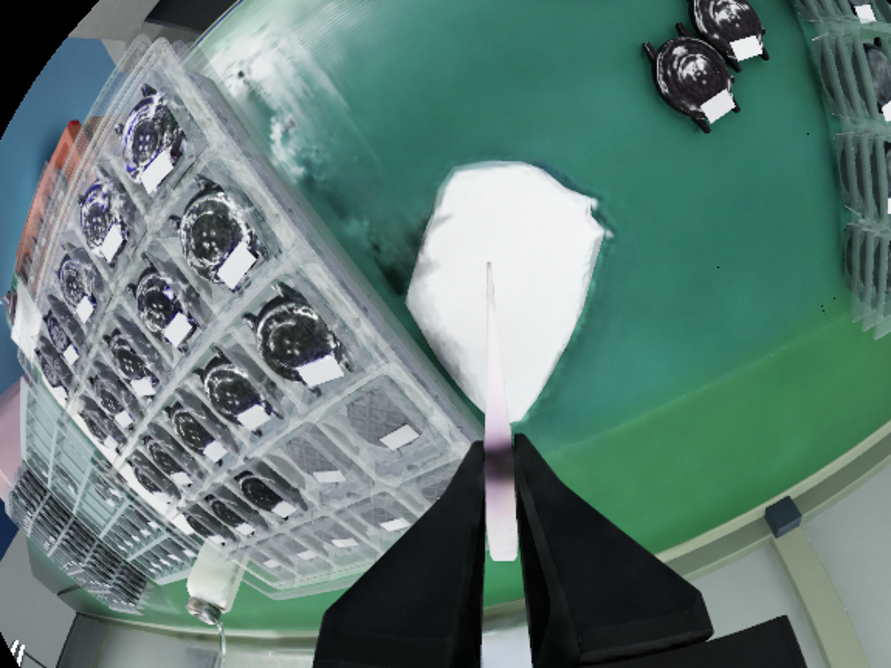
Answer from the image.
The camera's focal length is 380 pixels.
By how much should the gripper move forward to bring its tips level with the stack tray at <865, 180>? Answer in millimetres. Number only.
73
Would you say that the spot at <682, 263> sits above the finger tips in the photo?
yes
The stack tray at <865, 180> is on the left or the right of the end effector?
right
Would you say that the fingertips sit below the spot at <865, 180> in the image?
yes
